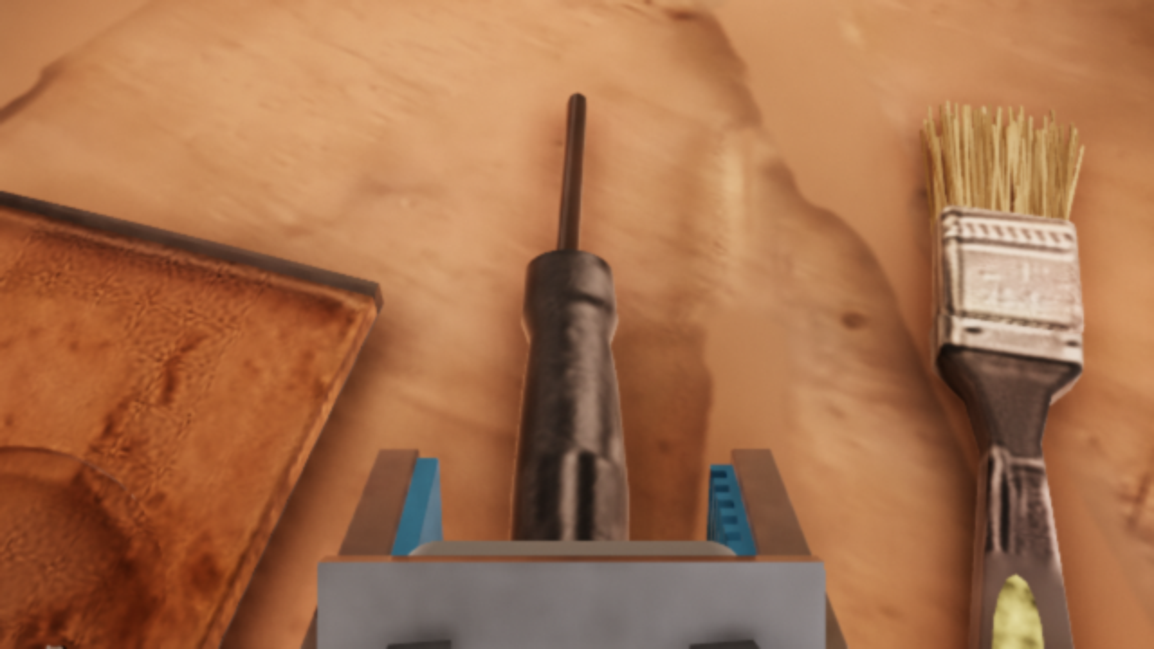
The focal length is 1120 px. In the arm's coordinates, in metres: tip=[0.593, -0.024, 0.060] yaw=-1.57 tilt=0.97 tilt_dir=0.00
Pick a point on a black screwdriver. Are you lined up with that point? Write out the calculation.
Black screwdriver: pixel (561, 359)
Going straight down, the gripper lands at: (574, 537)
Offset right in the image ≈ -0.003 m
Offset up in the image ≈ 0.033 m
Image right, in the arm's axes = (cos(yaw), sin(yaw)) = (cos(-1.57), sin(-1.57)) = (0.001, -1.000)
Image up, in the arm's axes = (-sin(yaw), cos(yaw)) = (1.000, 0.001)
Move = offset right * image right + offset up * image up = -0.003 * (0.001, -1.000) + 0.033 * (1.000, 0.001) = (0.033, 0.003) m
Target = tip + move = (0.593, -0.024) + (0.033, 0.003) = (0.626, -0.021) m
Length of the move = sqrt(0.033^2 + 0.003^2) = 0.033 m
Lined up (within 0.02 m)? 0.033 >= 0.02, so no
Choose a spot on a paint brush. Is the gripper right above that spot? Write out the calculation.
Paint brush: pixel (996, 282)
Going straight down, the gripper lands at: (574, 537)
Offset right in the image ≈ 0.079 m
Offset up in the image ≈ 0.056 m
Image right, in the arm's axes = (cos(yaw), sin(yaw)) = (cos(-1.57), sin(-1.57)) = (0.001, -1.000)
Image up, in the arm's axes = (-sin(yaw), cos(yaw)) = (1.000, 0.001)
Move = offset right * image right + offset up * image up = 0.079 * (0.001, -1.000) + 0.056 * (1.000, 0.001) = (0.056, -0.079) m
Target = tip + move = (0.593, -0.024) + (0.056, -0.079) = (0.649, -0.103) m
Length of the move = sqrt(0.056^2 + (-0.079)^2) = 0.097 m
Lined up (within 0.02 m)? 0.097 >= 0.02, so no
